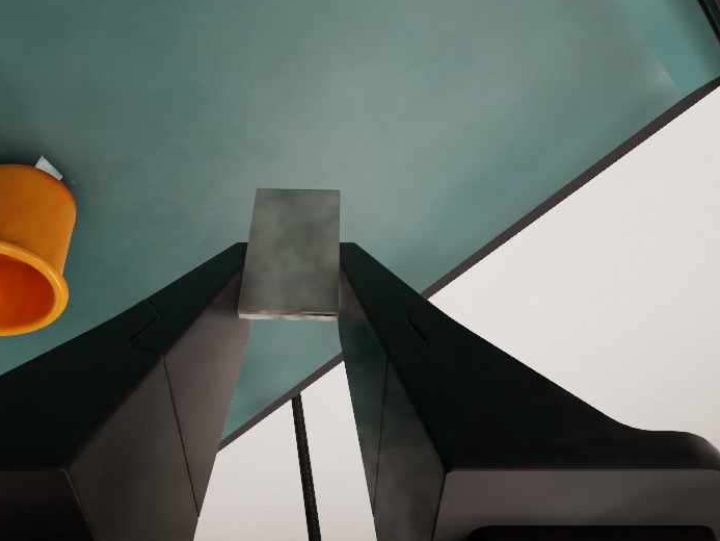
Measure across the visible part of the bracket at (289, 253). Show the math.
Actual size ≈ 1.9 cm
Endpoints: (246, 253), (339, 255)
Apparent size = √((339 − 246)² + (255 − 253)²) = 93 px
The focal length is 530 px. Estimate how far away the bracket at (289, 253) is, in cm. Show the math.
Distance = focal length × actual size / apparent size = 530 × 1.9 / 93 = 10.8 cm
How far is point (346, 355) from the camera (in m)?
0.102
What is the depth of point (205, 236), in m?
0.304
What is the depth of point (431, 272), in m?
0.359
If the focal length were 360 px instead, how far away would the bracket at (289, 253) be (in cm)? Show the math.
Distance = focal length × actual size / apparent size = 360 × 1.9 / 93 = 7.4 cm
